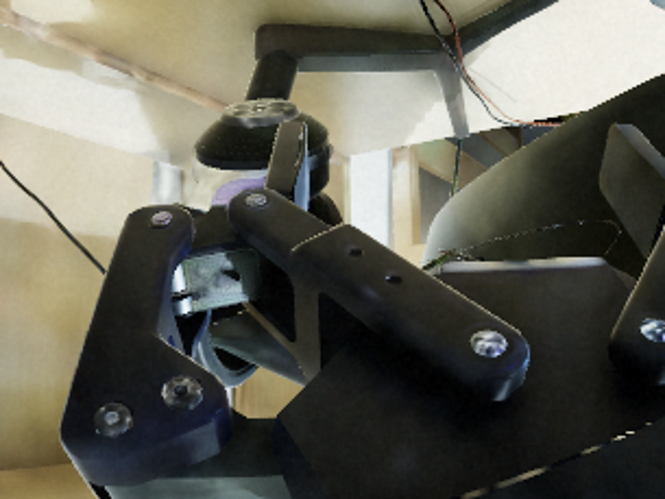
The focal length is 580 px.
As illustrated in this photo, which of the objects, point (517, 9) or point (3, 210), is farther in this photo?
point (3, 210)

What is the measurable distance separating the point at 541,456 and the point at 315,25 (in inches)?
18.88

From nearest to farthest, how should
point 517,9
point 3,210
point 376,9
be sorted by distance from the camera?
point 517,9
point 376,9
point 3,210

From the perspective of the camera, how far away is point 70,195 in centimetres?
73.6

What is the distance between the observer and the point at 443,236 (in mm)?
605

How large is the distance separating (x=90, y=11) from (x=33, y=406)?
1.634 feet

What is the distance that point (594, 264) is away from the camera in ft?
0.322

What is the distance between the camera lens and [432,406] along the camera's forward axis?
0.246 feet

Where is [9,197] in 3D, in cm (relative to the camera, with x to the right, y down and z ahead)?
(-41.0, -5.4, 65.5)

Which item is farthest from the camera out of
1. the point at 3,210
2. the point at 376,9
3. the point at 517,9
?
the point at 3,210

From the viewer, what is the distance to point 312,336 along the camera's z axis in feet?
0.339

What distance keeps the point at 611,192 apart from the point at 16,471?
0.732 m

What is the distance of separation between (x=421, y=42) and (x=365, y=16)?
0.199 ft

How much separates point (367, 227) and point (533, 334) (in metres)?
1.434

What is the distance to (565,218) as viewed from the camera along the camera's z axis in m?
0.374

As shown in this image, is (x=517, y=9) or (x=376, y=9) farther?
(x=376, y=9)

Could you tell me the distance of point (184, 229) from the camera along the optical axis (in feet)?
0.348

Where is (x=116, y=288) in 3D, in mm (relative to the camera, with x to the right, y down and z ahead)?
(-36, 7, 92)

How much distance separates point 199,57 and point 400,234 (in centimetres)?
111.5

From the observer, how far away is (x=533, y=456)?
6.7 centimetres

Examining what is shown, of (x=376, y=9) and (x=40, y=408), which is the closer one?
(x=376, y=9)

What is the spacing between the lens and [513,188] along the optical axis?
1.497ft

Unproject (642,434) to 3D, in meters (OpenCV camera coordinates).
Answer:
(0.025, 0.016, 0.041)
